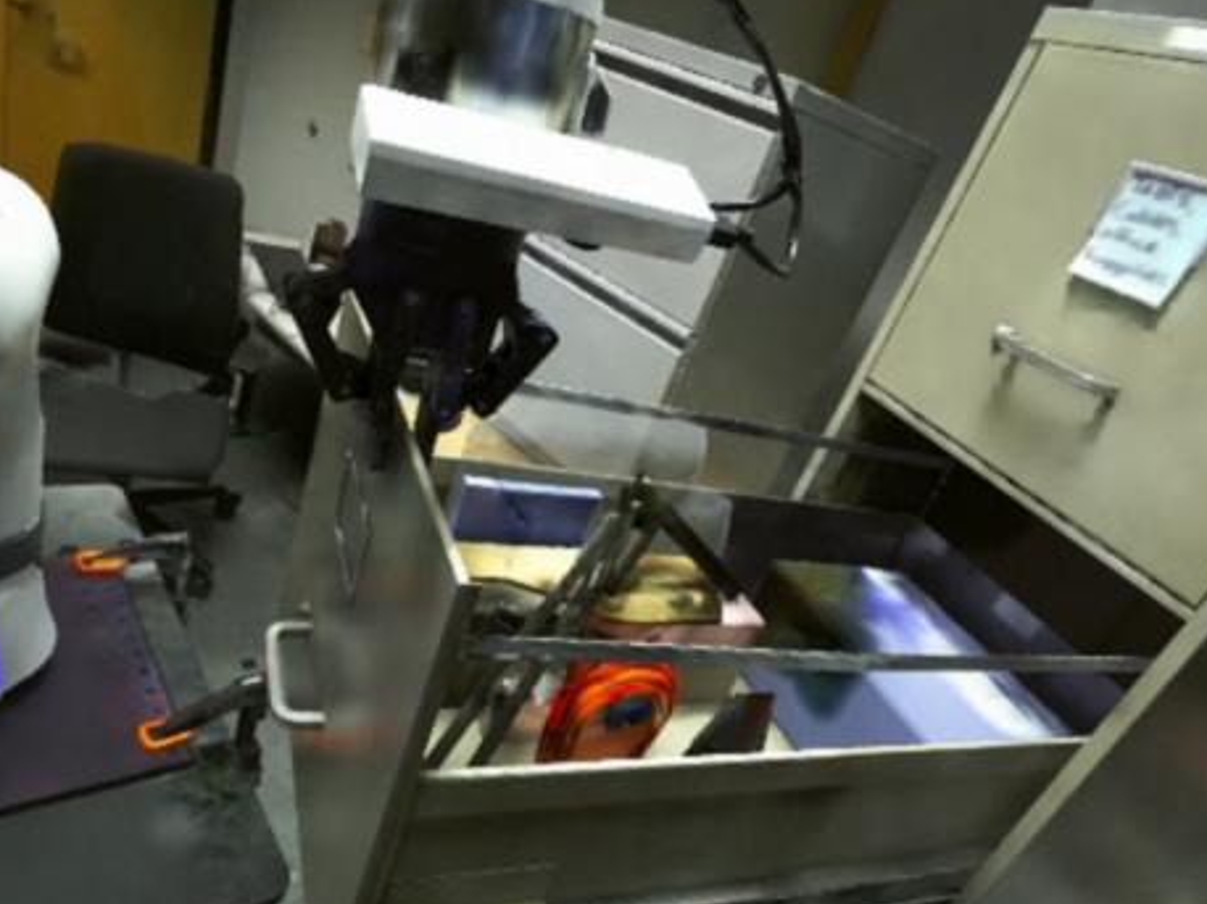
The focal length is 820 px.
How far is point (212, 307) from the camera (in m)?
2.011
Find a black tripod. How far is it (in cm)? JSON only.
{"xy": [646, 515], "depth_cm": 68.0}
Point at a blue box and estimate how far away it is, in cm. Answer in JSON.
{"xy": [478, 520], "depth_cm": 67.9}
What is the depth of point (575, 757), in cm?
58.5
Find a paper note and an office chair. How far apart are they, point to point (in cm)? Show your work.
Paper note: at (1166, 249), depth ≈ 56.5 cm
Office chair: at (167, 307), depth ≈ 200.5 cm
Offset across the image ≈ 141.8 cm
Depth offset = 200.5 - 56.5 = 144.0 cm
Distance = √(offset across the image² + depth offset²) = √(141.8² + 144.0²) = 202.1 cm
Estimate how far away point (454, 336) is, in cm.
39.0
